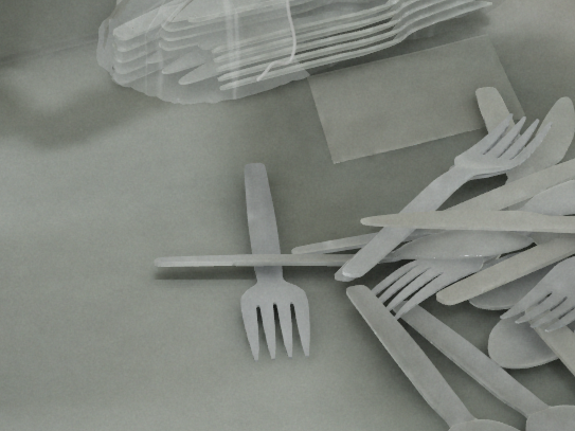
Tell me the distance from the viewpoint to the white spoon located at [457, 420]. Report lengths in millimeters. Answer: 960
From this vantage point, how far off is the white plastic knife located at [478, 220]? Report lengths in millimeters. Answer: 1066
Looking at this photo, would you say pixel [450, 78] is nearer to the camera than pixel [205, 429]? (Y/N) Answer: N.
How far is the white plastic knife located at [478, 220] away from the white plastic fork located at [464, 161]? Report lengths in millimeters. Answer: 63
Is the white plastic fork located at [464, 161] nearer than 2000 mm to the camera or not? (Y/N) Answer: Y.
